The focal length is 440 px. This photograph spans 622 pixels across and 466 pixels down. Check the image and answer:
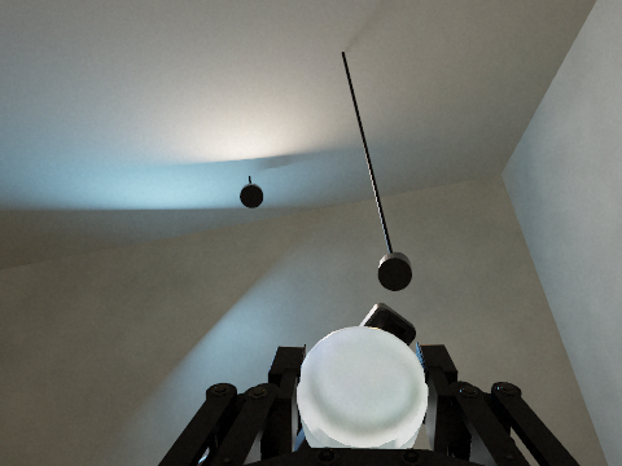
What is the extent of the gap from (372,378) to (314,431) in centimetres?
2.1

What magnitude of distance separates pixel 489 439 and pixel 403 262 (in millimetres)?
1620

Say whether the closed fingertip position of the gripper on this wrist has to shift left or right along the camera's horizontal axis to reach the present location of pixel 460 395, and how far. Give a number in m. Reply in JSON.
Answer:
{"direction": "right", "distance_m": 0.022}

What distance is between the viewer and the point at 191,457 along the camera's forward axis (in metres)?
0.093

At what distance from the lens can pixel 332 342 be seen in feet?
0.432

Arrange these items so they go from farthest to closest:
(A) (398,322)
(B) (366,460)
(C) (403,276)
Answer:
(C) (403,276) → (A) (398,322) → (B) (366,460)

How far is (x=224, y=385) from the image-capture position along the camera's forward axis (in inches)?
4.65

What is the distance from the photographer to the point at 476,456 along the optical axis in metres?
0.097

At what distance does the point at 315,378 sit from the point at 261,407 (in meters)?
0.020

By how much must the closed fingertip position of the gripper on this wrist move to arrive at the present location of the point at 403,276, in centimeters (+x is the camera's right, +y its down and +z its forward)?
(34.1, 12.7, 154.6)

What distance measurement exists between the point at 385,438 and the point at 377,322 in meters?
0.257

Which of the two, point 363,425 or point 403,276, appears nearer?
point 363,425

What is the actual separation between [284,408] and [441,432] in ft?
0.134

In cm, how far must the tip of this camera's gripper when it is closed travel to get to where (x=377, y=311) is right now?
22.8

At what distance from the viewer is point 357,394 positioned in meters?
0.120

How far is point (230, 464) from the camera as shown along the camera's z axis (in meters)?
0.091

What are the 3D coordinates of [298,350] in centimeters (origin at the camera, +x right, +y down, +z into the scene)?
(-0.4, 3.6, 13.7)

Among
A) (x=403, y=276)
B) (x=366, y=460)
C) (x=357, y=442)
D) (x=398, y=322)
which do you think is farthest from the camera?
(x=403, y=276)

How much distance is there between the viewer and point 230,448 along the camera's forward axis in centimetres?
9.5

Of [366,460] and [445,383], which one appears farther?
[445,383]

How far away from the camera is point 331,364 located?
12.7cm

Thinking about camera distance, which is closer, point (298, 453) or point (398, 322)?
point (298, 453)

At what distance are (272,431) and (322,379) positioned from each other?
19 millimetres

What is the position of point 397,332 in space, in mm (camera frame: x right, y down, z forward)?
(76, 88, 387)

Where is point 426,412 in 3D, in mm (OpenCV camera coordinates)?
(33, 51, 123)

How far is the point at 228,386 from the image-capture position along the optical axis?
11.7 cm

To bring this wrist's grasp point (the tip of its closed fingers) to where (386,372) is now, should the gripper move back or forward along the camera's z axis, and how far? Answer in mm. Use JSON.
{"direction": "back", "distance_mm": 18}
